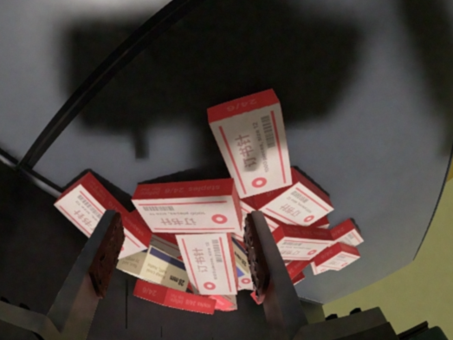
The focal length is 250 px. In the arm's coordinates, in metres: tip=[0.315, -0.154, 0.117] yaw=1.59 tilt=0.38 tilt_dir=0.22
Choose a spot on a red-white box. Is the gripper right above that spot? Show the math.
Red-white box: at (207, 254)
Where the gripper would land: (179, 151)
Offset right in the picture ≈ 0.016 m
Offset up in the picture ≈ -0.070 m
Picture right, in the arm's axes = (cos(yaw), sin(yaw)) = (cos(1.59), sin(1.59)) = (-0.019, 1.000)
Picture up, in the arm's axes = (-sin(yaw), cos(yaw)) = (-1.000, -0.019)
Move = offset right × picture right + offset up × picture up = 0.016 × (-0.019, 1.000) + (-0.070) × (-1.000, -0.019) = (0.070, 0.017) m
Goal = tip + move = (0.315, -0.154) + (0.070, 0.017) = (0.385, -0.137) m
Length of the move = √(0.070² + 0.017²) = 0.072 m
Lined up (within 0.02 m)? 0.072 ≥ 0.02, so no
